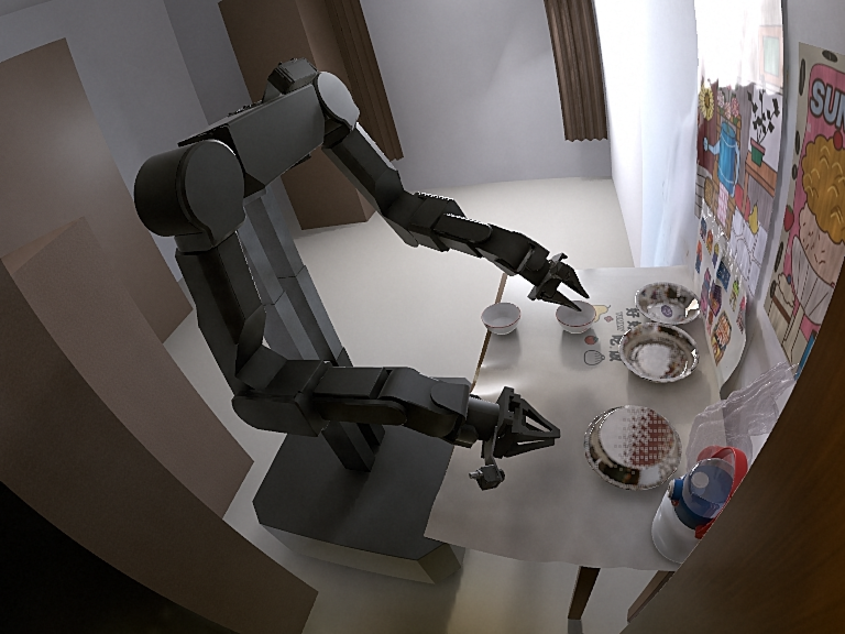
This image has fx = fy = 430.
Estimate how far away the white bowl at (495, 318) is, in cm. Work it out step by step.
Physical size ≈ 8.4 cm
Edges: (481, 318), (520, 318)
Apparent size = 520 − 481 = 39 px
Depth = focal length × physical size / apparent size = 430 × 8.4 / 39 = 92.6 cm
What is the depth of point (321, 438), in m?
1.290
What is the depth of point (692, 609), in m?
0.292
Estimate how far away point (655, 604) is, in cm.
43.8
